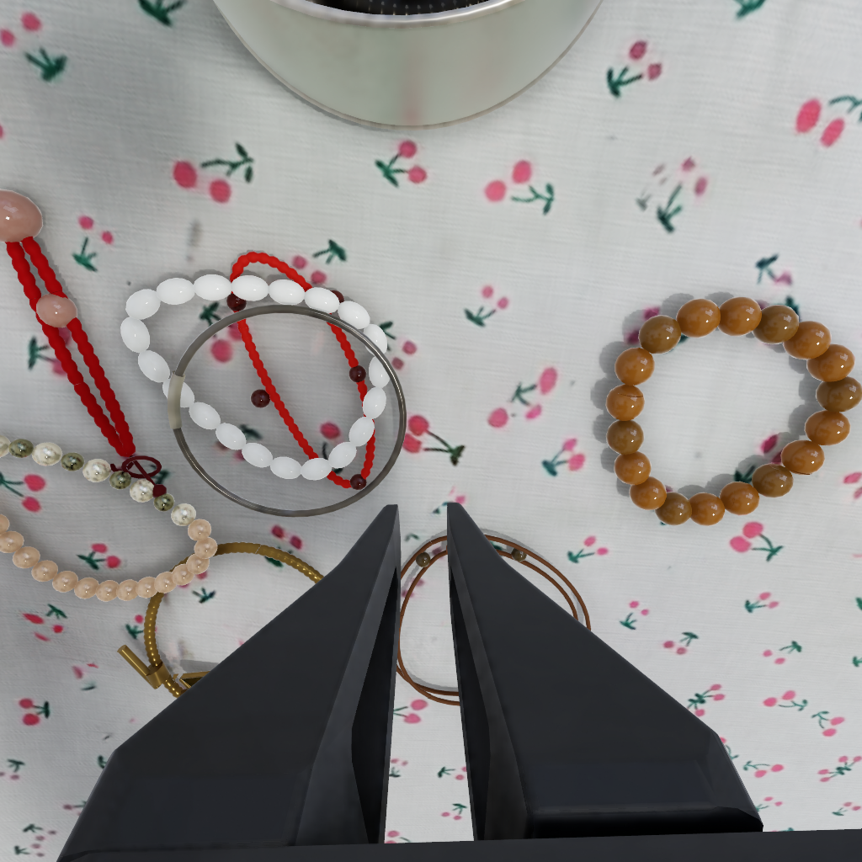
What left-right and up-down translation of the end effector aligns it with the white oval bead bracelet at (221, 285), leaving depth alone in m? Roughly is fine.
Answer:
0.05 metres to the left, 0.05 metres up
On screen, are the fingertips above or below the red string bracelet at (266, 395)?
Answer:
Below
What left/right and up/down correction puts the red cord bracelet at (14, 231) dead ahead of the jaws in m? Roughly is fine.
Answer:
0.10 metres to the left, 0.06 metres up
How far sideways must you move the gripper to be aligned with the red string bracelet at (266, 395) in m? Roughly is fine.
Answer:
0.05 metres to the left
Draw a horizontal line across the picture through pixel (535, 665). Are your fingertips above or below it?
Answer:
Above
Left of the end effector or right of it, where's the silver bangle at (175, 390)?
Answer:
Left
